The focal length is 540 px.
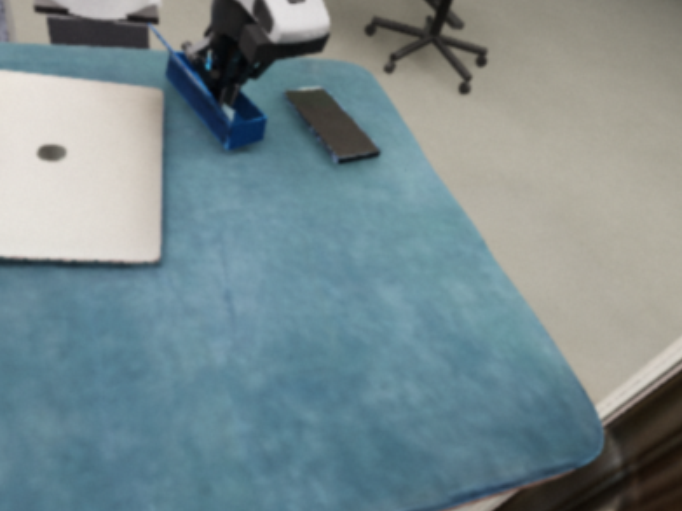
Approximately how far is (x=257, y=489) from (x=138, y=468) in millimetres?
88

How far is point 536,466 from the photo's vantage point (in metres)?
0.464

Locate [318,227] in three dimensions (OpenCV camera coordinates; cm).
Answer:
(-2.6, -3.1, 61.1)

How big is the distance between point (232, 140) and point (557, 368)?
445mm

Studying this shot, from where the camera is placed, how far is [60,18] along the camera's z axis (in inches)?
31.14

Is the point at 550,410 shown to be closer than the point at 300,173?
Yes

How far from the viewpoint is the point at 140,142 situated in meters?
0.621

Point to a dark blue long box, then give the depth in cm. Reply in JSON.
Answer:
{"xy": [243, 107], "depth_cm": 70.0}

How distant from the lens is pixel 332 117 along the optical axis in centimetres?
75.9

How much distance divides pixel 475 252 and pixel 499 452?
25.4cm

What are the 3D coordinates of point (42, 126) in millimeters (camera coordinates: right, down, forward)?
(-330, -142, 597)

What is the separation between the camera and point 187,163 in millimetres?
634

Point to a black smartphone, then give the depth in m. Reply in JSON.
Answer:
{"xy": [320, 114], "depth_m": 0.758}

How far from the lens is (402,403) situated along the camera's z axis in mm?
476

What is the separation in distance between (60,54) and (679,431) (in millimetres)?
829

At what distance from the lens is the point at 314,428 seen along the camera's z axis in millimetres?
439

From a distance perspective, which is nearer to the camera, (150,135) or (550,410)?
(550,410)

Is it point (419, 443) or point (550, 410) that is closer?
point (419, 443)

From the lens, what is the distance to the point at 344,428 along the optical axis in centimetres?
44.6

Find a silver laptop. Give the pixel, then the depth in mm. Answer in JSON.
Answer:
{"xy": [58, 138], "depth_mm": 590}
